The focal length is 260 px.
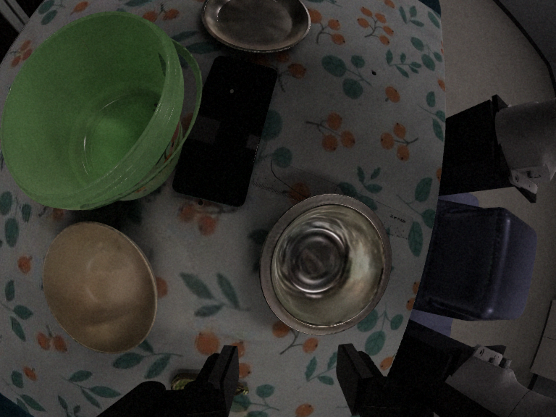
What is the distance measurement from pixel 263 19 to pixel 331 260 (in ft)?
1.008

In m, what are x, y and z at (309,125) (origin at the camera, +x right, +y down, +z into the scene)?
(0.035, -0.092, 0.275)

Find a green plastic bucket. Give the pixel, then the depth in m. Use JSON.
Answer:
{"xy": [98, 61], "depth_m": 0.165}

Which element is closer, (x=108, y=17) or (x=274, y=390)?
(x=108, y=17)

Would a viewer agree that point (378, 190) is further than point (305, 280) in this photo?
Yes

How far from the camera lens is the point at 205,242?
9.64 inches

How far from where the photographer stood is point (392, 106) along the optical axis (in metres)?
0.299

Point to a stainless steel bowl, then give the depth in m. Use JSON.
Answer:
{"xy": [316, 267], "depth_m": 0.266}

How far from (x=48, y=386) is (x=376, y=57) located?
2.105 feet

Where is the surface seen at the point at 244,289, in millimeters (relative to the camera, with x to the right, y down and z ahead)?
(-34, 82, 251)

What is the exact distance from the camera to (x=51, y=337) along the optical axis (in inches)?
7.67

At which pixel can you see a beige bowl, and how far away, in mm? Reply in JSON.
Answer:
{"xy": [106, 263], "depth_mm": 216}

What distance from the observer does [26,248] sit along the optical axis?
0.637 ft

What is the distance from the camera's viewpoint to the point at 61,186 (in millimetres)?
155

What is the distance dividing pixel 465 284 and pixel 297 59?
45.8 centimetres

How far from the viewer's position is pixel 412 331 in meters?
0.463

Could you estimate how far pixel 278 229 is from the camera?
0.215 metres

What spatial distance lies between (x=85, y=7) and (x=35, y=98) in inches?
9.18

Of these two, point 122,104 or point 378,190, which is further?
point 378,190

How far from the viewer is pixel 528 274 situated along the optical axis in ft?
1.115

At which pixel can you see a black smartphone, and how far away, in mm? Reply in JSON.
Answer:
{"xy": [211, 150], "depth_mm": 243}
